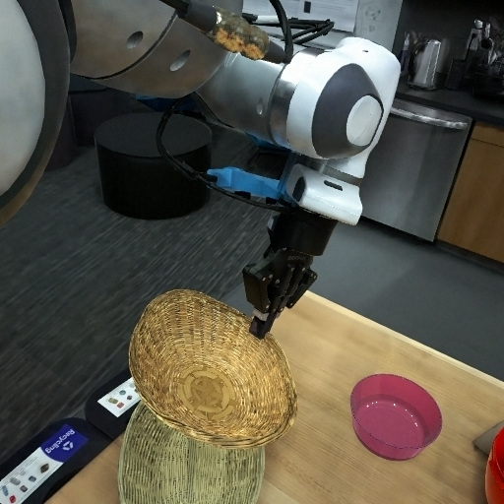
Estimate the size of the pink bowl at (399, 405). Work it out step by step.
Physical size ≈ 11.9 cm
Opposite edges: (352, 417), (441, 417)
Size in pixels = 441 - 352 = 89 px
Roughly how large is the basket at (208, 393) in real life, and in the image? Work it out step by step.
Physical size ≈ 21.0 cm
Opposite edges: (132, 333), (297, 415)
Size in pixels = sqrt((297 - 132)^2 + (415 - 333)^2) = 184 px
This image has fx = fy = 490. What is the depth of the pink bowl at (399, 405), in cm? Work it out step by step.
Distance from the camera = focal length * physical size / size in pixels = 490 * 11.9 / 89 = 65.5 cm
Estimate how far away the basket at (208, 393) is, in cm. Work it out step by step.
Distance from the camera = focal length * physical size / size in pixels = 490 * 21.0 / 184 = 55.9 cm
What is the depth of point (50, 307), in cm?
228.3
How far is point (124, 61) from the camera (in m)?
0.236
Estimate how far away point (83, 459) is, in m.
1.097
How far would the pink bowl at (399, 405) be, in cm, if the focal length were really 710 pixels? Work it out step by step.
Distance from the camera = focal length * physical size / size in pixels = 710 * 11.9 / 89 = 94.9 cm
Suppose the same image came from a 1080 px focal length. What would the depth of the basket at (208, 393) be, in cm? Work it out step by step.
Distance from the camera = focal length * physical size / size in pixels = 1080 * 21.0 / 184 = 123.3 cm
